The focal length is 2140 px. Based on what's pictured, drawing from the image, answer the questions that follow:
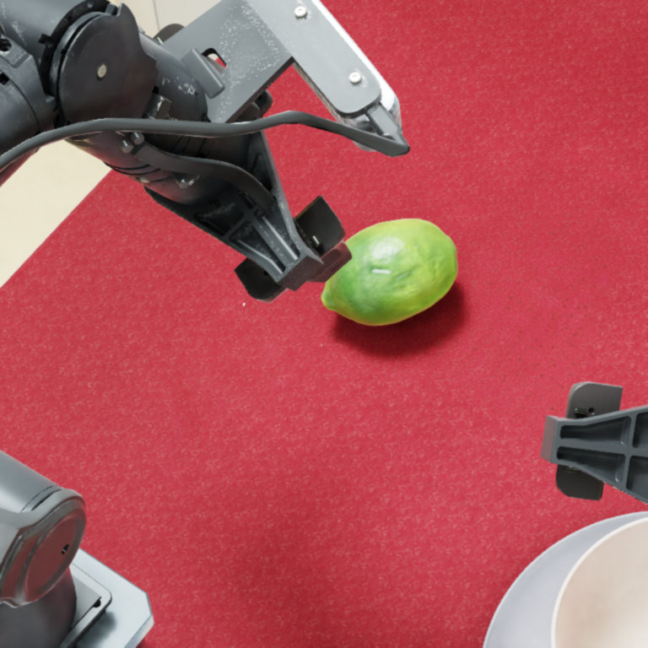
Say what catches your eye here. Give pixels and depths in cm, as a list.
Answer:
- green lime [390, 265]: 127.4 cm

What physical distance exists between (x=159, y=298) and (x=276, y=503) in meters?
0.164

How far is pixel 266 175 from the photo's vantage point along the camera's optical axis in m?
0.991

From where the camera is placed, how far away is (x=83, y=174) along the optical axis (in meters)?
2.320

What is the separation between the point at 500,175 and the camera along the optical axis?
137.8 centimetres

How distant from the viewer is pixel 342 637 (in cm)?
121.6

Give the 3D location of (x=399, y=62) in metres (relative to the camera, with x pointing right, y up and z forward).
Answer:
(0.051, 0.175, 1.430)

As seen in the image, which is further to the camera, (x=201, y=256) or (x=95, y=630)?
(x=201, y=256)

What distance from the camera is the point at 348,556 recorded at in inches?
48.91

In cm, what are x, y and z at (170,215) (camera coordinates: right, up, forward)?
(-9.8, 7.0, 137.4)

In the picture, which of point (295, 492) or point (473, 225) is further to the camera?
point (473, 225)

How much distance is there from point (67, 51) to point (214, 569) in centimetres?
47.3

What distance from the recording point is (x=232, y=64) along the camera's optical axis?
957 millimetres

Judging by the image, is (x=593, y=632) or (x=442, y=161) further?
(x=442, y=161)

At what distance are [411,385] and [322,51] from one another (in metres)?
0.390

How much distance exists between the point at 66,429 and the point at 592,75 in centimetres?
42.3

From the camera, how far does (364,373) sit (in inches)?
51.41

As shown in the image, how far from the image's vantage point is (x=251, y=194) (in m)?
0.976
